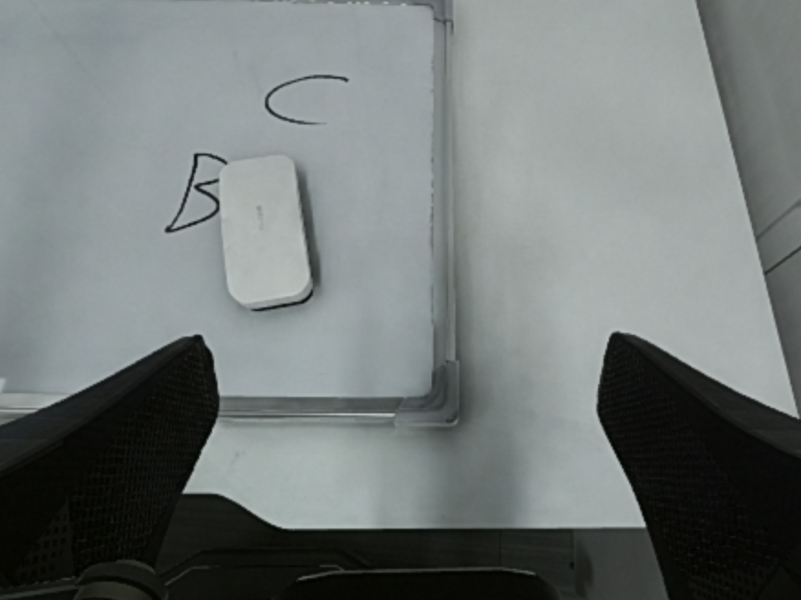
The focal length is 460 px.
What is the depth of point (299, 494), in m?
0.33
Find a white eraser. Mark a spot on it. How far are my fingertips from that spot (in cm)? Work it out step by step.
Where the fingertips would meet: at (410, 364), depth ≈ 12.3 cm
White eraser: at (275, 262), depth ≈ 34.3 cm
Forward = object depth − fingertip depth = 34.3 − 12.3 = 22.0 cm
Right of the fingertips ≈ -11.2 cm
Down from the fingertips ≈ -7.5 cm
Distance = √(forward² + right² + down²) = √(22.0² + (-11.2)² + (-7.5)²) = 25.8 cm
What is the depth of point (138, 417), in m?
0.09
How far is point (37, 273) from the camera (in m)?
0.37
